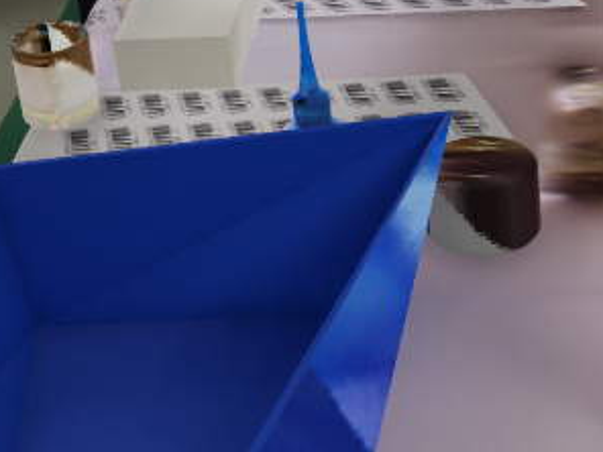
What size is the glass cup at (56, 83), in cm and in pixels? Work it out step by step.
Actual size ≈ 8.2 cm
Opposite edges: (46, 22), (64, 127)
Size in pixels = √((64 − 46)² + (127 − 22)²) = 107 px
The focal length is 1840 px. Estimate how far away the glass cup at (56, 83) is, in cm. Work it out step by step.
Distance from the camera = focal length × actual size ÷ size in pixels = 1840 × 8.2 ÷ 107 = 141.0 cm
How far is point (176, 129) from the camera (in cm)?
131.5
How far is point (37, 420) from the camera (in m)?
1.042
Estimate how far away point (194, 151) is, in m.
1.047
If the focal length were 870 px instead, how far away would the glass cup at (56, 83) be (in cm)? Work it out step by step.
Distance from the camera = focal length × actual size ÷ size in pixels = 870 × 8.2 ÷ 107 = 66.7 cm
